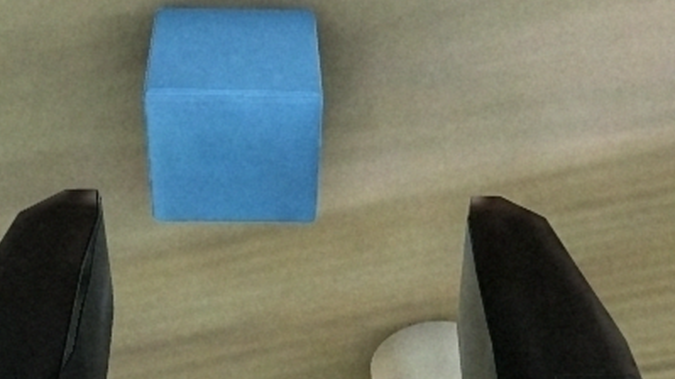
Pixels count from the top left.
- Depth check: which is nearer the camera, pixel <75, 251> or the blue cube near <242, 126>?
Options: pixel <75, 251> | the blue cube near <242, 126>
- pixel <75, 251>
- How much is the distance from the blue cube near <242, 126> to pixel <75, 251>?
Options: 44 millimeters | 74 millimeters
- 44 millimeters
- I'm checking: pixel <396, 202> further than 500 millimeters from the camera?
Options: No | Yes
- No
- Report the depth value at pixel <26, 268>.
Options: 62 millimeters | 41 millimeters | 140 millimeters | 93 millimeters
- 140 millimeters
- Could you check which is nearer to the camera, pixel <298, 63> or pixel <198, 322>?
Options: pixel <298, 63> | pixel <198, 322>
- pixel <298, 63>
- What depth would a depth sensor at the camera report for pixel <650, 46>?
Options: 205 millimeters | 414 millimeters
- 205 millimeters
